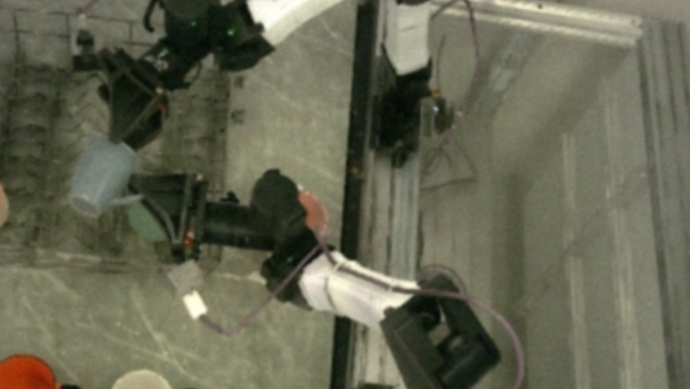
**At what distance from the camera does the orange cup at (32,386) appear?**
134cm

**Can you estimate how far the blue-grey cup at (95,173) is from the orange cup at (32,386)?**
35cm

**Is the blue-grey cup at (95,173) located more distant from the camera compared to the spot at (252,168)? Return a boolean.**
False

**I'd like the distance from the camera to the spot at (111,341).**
140cm

